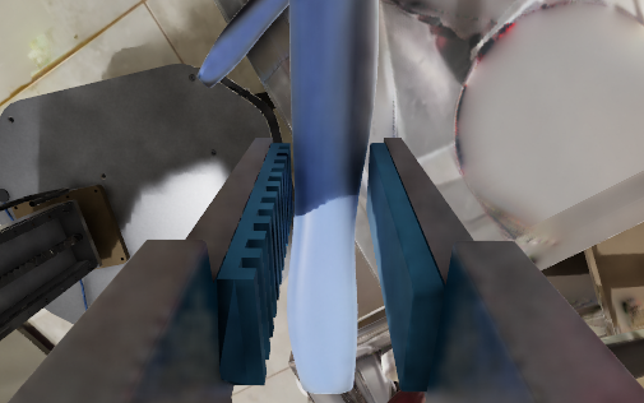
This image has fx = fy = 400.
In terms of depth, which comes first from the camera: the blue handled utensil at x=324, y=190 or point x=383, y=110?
the blue handled utensil at x=324, y=190

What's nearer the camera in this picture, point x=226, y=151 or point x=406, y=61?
point x=406, y=61

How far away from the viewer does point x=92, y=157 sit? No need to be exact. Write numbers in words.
seventy-nine centimetres

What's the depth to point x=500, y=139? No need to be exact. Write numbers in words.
twenty-eight centimetres

